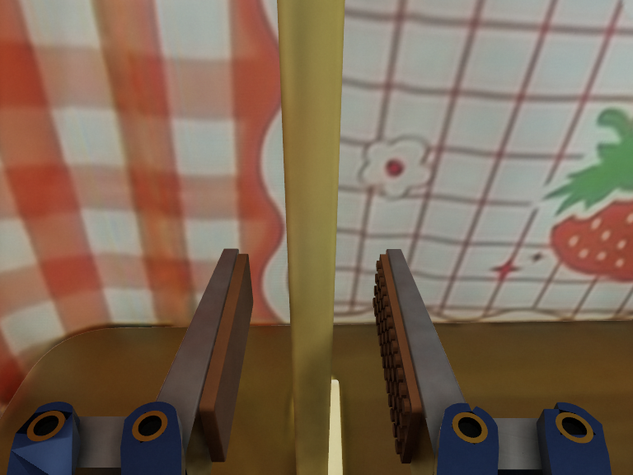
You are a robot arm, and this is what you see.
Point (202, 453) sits 3.5 inches from the camera.
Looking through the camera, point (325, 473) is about 7.0 inches away.
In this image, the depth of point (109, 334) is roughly 14.9 inches.
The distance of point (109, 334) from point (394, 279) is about 13.1 inches.
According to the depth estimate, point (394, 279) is 4.7 inches from the camera.
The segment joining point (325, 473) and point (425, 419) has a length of 4.4 inches.
